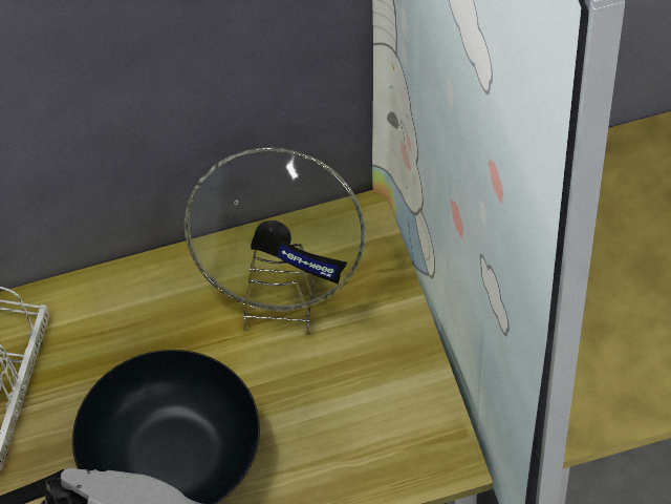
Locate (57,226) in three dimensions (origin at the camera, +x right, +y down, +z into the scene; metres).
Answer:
(-0.474, -0.044, 3.135)

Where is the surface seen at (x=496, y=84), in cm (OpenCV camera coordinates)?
(20.3, -21.1, 232.9)

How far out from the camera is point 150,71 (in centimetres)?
288.1

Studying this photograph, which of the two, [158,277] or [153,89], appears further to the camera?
[158,277]

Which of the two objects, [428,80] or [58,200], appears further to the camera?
[58,200]

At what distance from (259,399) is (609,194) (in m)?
0.736

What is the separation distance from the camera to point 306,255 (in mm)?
3031

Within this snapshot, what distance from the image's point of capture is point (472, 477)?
302.1 cm

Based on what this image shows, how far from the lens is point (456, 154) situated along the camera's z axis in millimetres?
2706

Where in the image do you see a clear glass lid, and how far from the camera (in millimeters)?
[253,189], 3043 millimeters

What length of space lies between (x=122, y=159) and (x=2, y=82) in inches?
12.70

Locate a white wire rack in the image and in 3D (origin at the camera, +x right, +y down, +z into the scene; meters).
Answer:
[12,420], at (-0.542, 0.282, 3.086)

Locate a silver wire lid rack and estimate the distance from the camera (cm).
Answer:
[307,323], 315.6 cm

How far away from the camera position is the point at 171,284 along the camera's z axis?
127.75 inches

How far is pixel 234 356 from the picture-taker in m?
3.162

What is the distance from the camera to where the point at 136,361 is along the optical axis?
3.070 m

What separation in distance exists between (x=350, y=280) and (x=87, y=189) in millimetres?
491

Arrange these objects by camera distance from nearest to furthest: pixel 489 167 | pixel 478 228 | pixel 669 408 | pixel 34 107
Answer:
1. pixel 489 167
2. pixel 478 228
3. pixel 34 107
4. pixel 669 408

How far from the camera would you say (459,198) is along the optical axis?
9.062 feet

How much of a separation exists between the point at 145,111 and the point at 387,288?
55.5 centimetres
